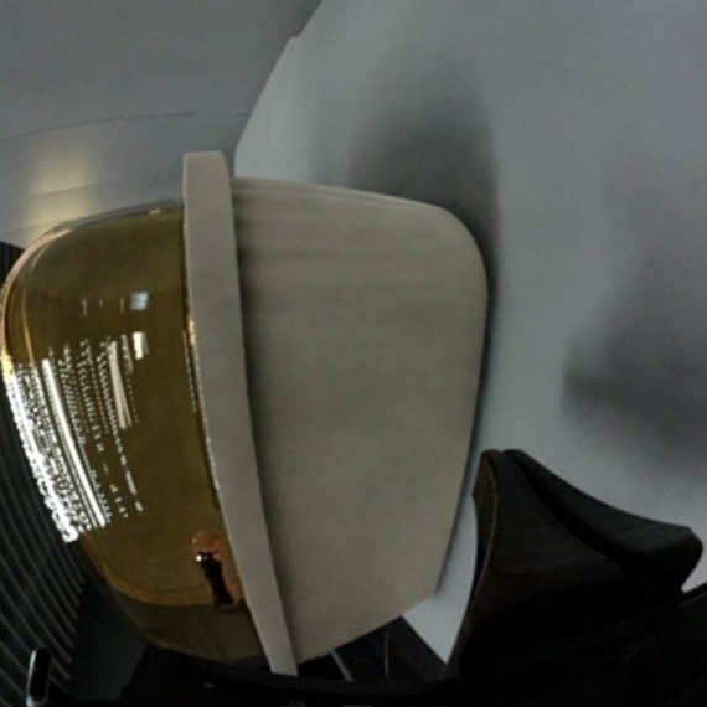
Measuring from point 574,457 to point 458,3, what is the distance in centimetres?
25.5

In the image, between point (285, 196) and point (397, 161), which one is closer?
point (285, 196)

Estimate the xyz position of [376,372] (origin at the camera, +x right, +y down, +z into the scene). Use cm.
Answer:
(0.9, 0.8, 14.5)

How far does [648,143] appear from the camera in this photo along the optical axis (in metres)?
0.085

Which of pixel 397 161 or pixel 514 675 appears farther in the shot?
pixel 397 161

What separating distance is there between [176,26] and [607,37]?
0.517 m

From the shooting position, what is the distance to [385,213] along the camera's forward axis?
0.486 feet

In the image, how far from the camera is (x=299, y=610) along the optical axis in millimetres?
163

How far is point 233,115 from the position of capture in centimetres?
61.9

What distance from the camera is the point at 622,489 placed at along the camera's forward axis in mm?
112

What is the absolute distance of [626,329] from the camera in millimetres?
109

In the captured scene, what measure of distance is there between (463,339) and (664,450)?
10.2 cm

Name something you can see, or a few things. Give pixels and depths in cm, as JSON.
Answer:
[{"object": "box", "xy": [208, 386], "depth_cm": 10.1}]

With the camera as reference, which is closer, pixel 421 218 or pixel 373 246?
pixel 373 246

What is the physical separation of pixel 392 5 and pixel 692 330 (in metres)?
0.292

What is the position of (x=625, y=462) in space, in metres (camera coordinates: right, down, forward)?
(0.107, 0.042, 0.112)

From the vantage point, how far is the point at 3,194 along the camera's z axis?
0.622 metres

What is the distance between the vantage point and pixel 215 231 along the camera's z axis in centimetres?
9.7
